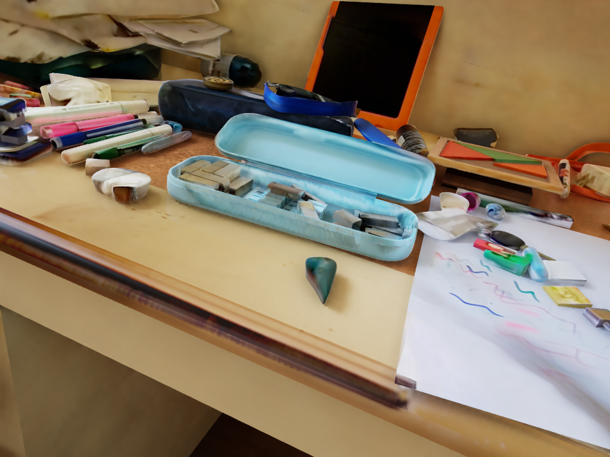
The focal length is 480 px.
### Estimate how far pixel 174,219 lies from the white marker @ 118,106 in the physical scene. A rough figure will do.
23 centimeters

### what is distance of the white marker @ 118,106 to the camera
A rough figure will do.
54 centimeters

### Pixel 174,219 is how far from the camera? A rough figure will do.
39 centimeters

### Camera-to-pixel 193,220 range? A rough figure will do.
39 centimeters

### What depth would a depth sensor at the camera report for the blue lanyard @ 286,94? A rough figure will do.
58 centimeters

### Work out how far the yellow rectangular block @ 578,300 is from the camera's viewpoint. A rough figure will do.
36 centimeters

